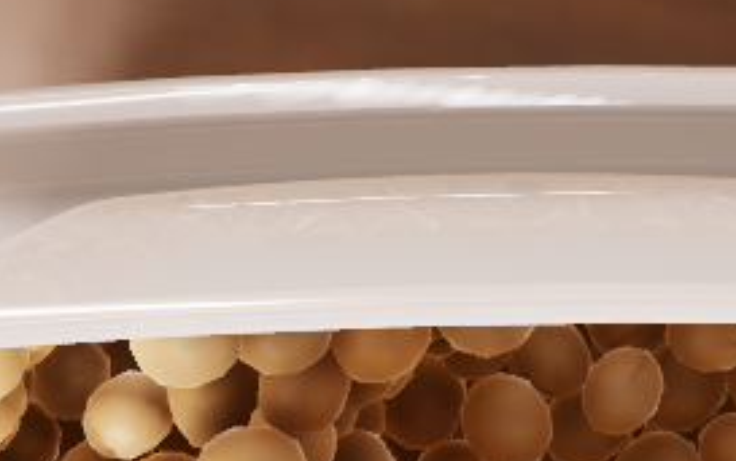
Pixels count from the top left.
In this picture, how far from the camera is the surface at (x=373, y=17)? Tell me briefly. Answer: Its depth is about 133 millimetres.
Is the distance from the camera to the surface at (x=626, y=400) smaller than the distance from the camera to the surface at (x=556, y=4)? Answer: yes
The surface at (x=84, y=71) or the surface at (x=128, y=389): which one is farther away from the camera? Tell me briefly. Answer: The surface at (x=84, y=71) is further.
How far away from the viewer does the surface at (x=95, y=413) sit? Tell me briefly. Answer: Estimated at 97 millimetres.
